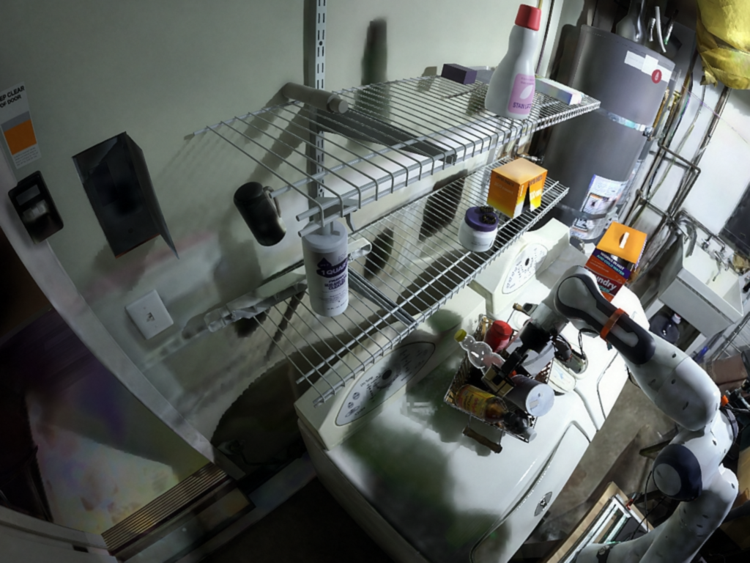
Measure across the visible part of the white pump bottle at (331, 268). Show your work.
Real size ≈ 7.9 cm
Endpoints: (304, 268), (347, 268)
Size in pixels = 347 − 304 = 43 px
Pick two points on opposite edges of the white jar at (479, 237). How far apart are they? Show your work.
Real size ≈ 9.7 cm
Endpoints: (458, 231), (493, 241)
Size in pixels = √((493 − 458)² + (241 − 231)²) = 36 px
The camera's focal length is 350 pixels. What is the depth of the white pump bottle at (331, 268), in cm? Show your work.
Distance = focal length × real size / size in pixels = 350 × 7.9 / 43 = 64.3 cm
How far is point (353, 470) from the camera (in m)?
0.774
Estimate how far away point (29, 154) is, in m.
0.278
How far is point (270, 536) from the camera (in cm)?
128.7
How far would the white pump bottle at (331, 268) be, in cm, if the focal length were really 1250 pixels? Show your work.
Distance = focal length × real size / size in pixels = 1250 × 7.9 / 43 = 229.7 cm
